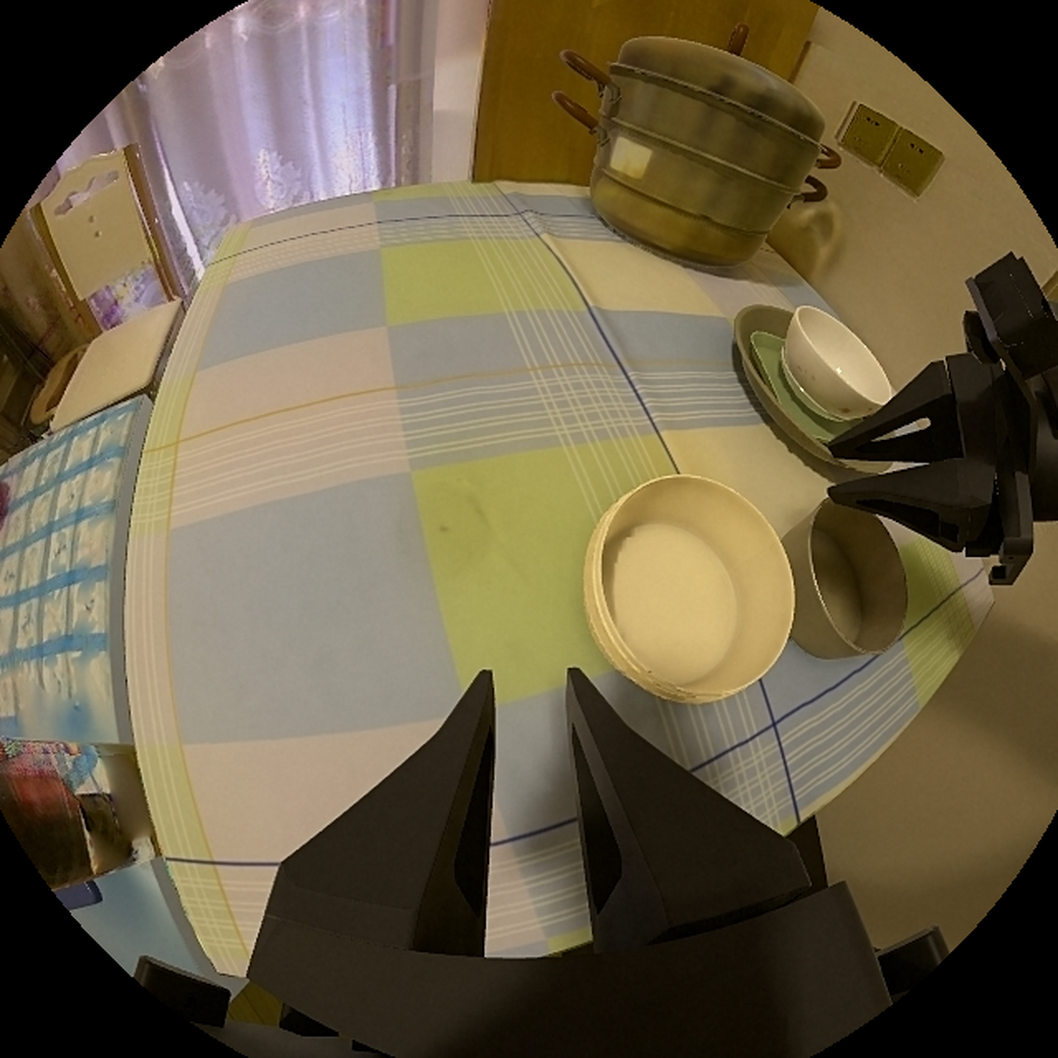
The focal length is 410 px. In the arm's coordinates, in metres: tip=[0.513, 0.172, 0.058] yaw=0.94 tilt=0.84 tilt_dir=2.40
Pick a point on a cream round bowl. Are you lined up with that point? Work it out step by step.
Cream round bowl: pixel (701, 548)
Going straight down, the gripper lands at: (504, 691)
Offset right in the picture: about 0.126 m
Offset up in the picture: about 0.082 m
Picture right, in the arm's axes = (cos(yaw), sin(yaw)) = (cos(0.94), sin(0.94)) = (0.590, 0.808)
Picture up, in the arm's axes = (-sin(yaw), cos(yaw)) = (-0.808, 0.590)
Move = offset right * picture right + offset up * picture up = 0.126 * (0.590, 0.808) + 0.082 * (-0.808, 0.590) = (0.008, 0.150) m
New position = tip + move = (0.513, 0.172) + (0.008, 0.150) = (0.521, 0.322) m
Distance to move = sqrt(0.008^2 + 0.150^2) = 0.150 m
Lined up (within 0.02 m)? 0.150 >= 0.02, so no
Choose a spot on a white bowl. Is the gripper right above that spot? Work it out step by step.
White bowl: pixel (825, 346)
Going straight down, the gripper lands at: (504, 691)
Offset right in the picture: about 0.328 m
Offset up in the picture: about 0.292 m
Picture right, in the arm's axes = (cos(yaw), sin(yaw)) = (cos(0.94), sin(0.94)) = (0.590, 0.808)
Picture up, in the arm's axes = (-sin(yaw), cos(yaw)) = (-0.808, 0.590)
Move = offset right * picture right + offset up * picture up = 0.328 * (0.590, 0.808) + 0.292 * (-0.808, 0.590) = (-0.042, 0.437) m
New position = tip + move = (0.513, 0.172) + (-0.042, 0.437) = (0.471, 0.609) m
Distance to move = sqrt((-0.042)^2 + 0.437^2) = 0.439 m
Lined up (within 0.02 m)? 0.439 >= 0.02, so no
